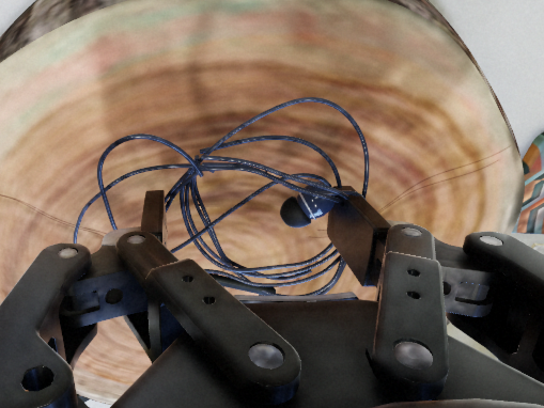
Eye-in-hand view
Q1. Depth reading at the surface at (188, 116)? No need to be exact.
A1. It's roughly 18 cm from the lens.

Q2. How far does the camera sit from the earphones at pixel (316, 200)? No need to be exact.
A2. Approximately 17 cm.

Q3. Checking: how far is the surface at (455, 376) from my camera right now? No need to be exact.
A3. I'd say 9 cm.

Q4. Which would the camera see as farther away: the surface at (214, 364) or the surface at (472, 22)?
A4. It's the surface at (472, 22).

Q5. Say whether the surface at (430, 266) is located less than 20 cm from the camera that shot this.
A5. Yes

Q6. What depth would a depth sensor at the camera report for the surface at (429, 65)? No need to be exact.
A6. About 19 cm.

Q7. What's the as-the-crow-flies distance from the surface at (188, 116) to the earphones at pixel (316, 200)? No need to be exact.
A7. Straight line: 6 cm.

